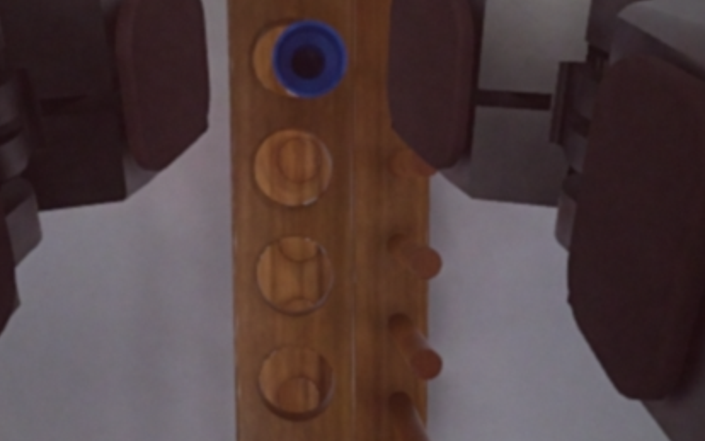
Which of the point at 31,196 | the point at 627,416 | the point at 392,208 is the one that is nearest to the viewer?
the point at 31,196

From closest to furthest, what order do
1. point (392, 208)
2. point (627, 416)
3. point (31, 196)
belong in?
point (31, 196) < point (392, 208) < point (627, 416)

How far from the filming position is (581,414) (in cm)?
28.8

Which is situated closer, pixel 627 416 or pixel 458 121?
pixel 458 121

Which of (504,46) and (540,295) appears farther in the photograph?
(540,295)

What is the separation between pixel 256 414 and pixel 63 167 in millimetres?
111

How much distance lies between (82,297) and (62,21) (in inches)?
7.75

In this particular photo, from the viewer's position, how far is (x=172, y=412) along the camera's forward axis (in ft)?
0.916

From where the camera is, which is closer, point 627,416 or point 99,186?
point 99,186

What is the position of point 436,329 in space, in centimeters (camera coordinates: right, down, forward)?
(3.3, 4.3, 28.2)

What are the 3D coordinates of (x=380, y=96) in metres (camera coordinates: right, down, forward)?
(0.010, -0.045, 0.261)

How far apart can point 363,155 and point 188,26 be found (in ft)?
0.470

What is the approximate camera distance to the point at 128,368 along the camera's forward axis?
0.277 m

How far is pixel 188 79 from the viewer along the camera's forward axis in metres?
0.125

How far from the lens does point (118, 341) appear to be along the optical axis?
276 mm

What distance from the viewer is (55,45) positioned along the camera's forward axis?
0.324 feet

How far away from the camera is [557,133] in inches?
4.19

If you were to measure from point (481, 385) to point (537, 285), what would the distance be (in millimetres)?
45

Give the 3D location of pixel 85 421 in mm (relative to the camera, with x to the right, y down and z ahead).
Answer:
(-107, 81, 277)

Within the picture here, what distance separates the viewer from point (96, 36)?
0.100 meters

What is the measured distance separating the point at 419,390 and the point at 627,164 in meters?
0.214

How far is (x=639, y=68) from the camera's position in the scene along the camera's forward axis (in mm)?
64
